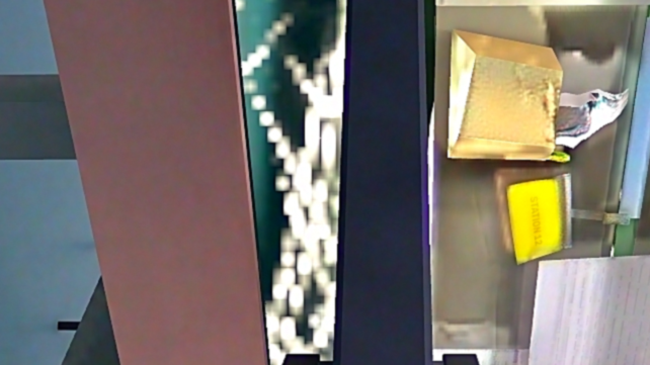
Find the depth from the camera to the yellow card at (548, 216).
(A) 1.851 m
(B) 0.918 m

(B) 0.918 m

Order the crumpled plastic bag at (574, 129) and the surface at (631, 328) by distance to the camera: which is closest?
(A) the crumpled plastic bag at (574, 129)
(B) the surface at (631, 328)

(A) the crumpled plastic bag at (574, 129)

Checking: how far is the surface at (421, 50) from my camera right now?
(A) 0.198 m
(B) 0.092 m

(A) 0.198 m

